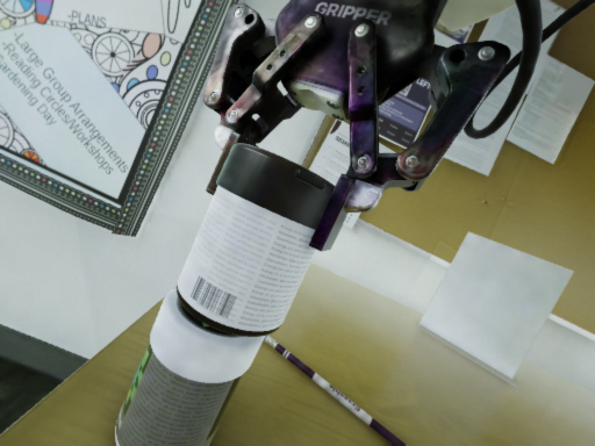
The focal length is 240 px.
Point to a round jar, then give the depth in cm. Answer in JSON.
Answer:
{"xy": [202, 407], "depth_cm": 12.1}

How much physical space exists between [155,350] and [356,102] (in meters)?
0.15

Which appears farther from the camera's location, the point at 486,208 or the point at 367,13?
the point at 486,208

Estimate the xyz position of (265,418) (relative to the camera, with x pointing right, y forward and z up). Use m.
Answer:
(-0.024, 0.181, -0.147)

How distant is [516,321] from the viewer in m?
0.56

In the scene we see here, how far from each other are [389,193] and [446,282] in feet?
1.00

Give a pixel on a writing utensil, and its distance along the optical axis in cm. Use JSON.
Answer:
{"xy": [359, 412], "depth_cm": 22.3}

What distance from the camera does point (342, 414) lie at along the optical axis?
219 mm

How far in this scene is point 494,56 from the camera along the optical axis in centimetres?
9.0

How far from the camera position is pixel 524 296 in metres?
0.56

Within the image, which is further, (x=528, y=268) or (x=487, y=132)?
(x=528, y=268)

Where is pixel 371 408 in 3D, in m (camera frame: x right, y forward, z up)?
(0.075, 0.245, -0.188)

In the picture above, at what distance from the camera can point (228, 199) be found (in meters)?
0.11

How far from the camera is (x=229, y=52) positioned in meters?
0.13

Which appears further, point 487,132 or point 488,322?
point 488,322

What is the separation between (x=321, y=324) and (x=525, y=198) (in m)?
0.86

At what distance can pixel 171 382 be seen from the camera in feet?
0.38

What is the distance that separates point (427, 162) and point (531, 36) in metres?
0.06

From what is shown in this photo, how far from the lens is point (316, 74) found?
4.61 inches
